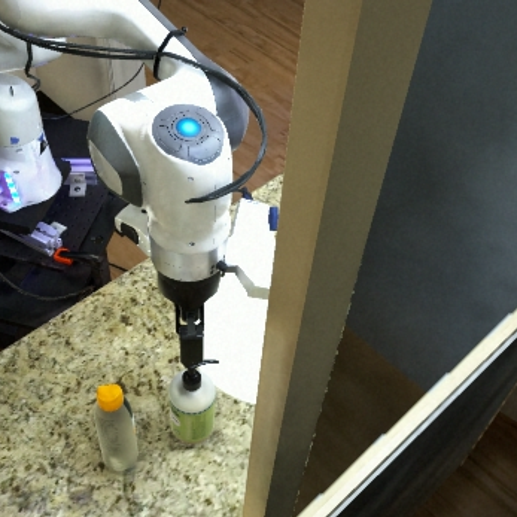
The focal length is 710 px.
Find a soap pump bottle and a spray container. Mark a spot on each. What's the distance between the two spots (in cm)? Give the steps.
Soap pump bottle: at (185, 407), depth ≈ 98.7 cm
Spray container: at (121, 459), depth ≈ 101.4 cm
Difference in the image plane ≈ 12.3 cm
Depth difference = 101.4 - 98.7 = 2.7 cm
Total distance = √(difference in the image plane² + depth difference²) = √(12.3² + 2.7²) = 12.6 cm
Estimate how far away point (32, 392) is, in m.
1.121
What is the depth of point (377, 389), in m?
0.699
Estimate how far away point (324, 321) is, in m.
0.425
